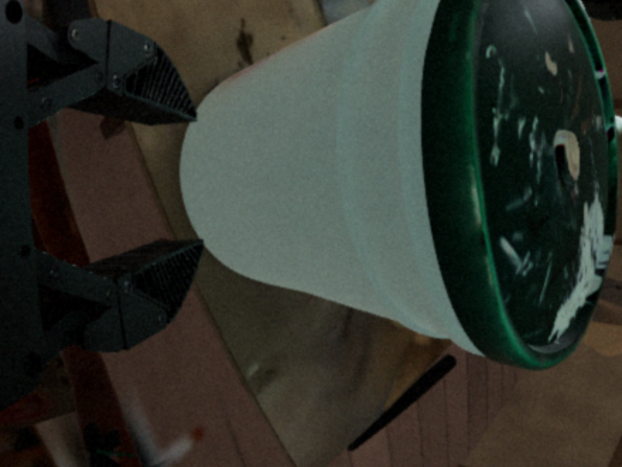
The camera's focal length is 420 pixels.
> Give me the range from the camera to the spot at pixel (331,283). I need it in m. Just the number.
0.191
> Which is the closer of the two, the spot at pixel (426,31) or the spot at pixel (99,412)?
spot at pixel (426,31)
> please estimate depth for the spot at pixel (207,227)
I need it in m. Just the number.
0.267
> Say which is more distant from the camera: the spot at pixel (405,23) or the spot at pixel (238,164).
spot at pixel (238,164)
> does the camera sit more than 0.14 meters from the spot at pixel (438,64)
Reply YES or NO.
NO.
> Please give distance of the spot at pixel (99,412) from the spot at pixel (238,164). I need it in m. Just the number.
0.245
> If you measured straight from the spot at pixel (426,31) to the spot at pixel (438,64) with a ruler, what would you get? I need it in m. Just the number.
0.021
